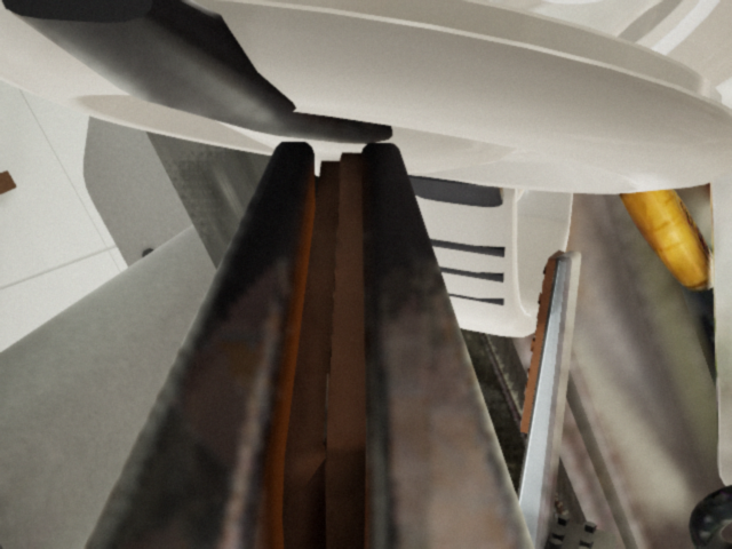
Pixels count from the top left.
Question: Relative to the camera, is the spot at pixel (630, 510) farther off than the spot at pixel (47, 243)?
[A] No [B] Yes
Answer: [A] No

Question: Relative to the camera, is the spot at pixel (551, 389) farther off than the spot at pixel (52, 297)?
[A] No [B] Yes
Answer: [A] No

Question: Relative to the camera, is the spot at pixel (697, 344) farther off than the spot at pixel (182, 403)?
[A] Yes [B] No
Answer: [A] Yes

Question: depth of the spot at pixel (399, 183)
[A] 0.045 m [B] 0.108 m [C] 0.070 m
Answer: [C] 0.070 m

